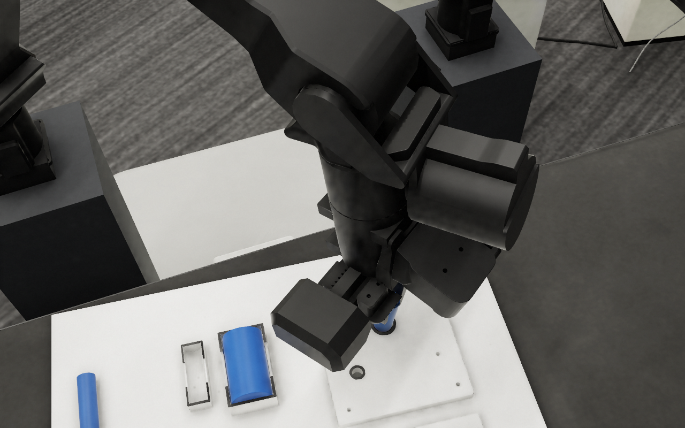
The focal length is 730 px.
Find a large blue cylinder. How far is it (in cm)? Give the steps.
Pixel: (249, 381)
Edges: (239, 327), (252, 399)
Size in the image = √((252 - 239)² + (399 - 327)²) = 73 px
Actual size ≈ 5.9 cm
Distance from the camera = focal length · actual size / size in the image = 730 · 5.9 / 73 = 59.0 cm
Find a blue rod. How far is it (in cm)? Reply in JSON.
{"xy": [88, 395], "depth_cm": 58.4}
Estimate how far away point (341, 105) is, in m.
0.38
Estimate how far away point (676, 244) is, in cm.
67.9
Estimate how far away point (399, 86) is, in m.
0.40
